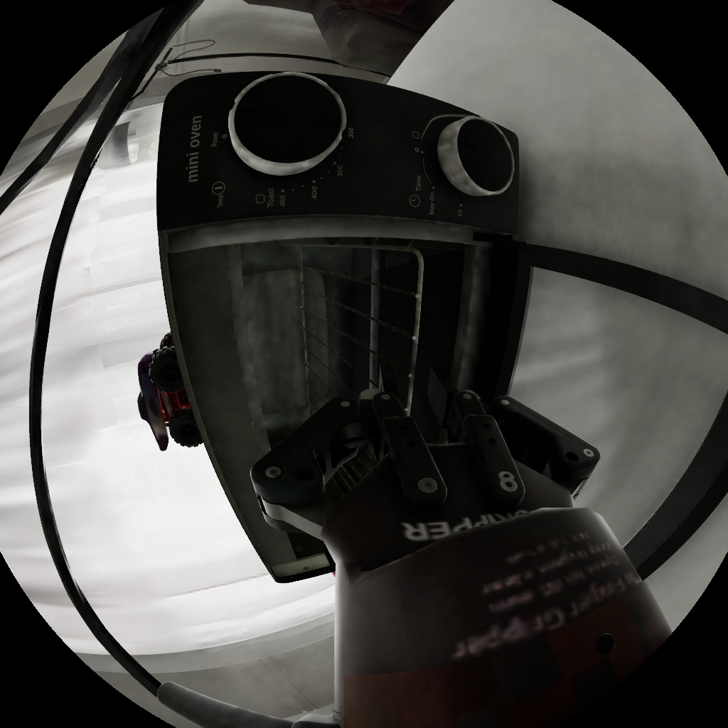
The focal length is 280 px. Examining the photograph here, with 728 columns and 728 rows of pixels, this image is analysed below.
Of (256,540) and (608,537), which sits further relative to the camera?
(256,540)

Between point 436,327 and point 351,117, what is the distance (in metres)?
0.169

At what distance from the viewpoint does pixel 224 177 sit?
81 millimetres

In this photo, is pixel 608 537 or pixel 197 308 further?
pixel 197 308

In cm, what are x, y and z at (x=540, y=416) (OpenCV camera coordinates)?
(8.0, 2.4, 10.9)

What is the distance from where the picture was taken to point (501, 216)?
13.3cm

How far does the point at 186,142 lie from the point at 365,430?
0.141m

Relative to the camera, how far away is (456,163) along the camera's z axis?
0.095 meters

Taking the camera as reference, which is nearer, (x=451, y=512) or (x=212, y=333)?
(x=451, y=512)

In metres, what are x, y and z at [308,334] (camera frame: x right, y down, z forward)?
(-0.068, -0.037, 0.344)

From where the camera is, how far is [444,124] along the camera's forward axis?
0.327ft

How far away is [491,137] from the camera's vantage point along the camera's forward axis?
0.093 m

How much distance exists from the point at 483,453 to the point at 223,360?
0.114m

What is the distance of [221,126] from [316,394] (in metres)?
0.339

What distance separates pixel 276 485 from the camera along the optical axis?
0.076 m

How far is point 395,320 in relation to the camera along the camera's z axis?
10.77 inches

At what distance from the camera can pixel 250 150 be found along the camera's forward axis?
6.8 centimetres
